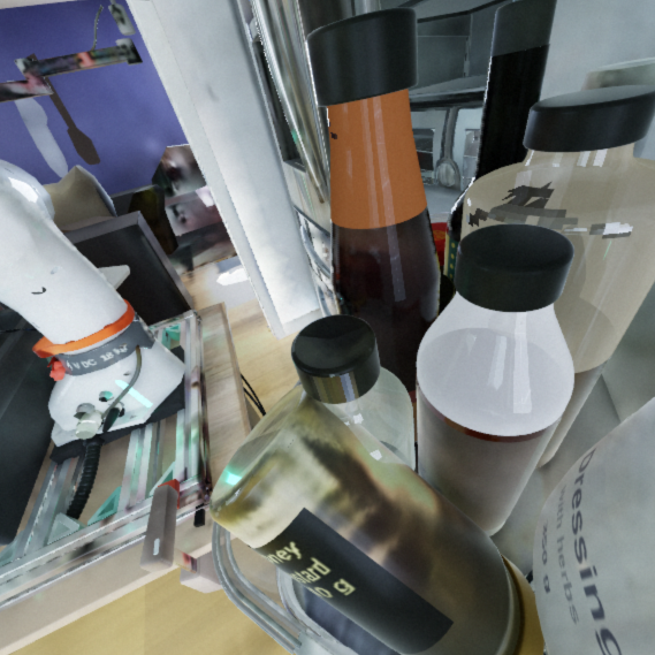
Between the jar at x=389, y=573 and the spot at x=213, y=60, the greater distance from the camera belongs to the spot at x=213, y=60.
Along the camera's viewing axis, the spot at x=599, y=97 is 3.5 inches out.
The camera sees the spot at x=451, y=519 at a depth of 4.6 inches.
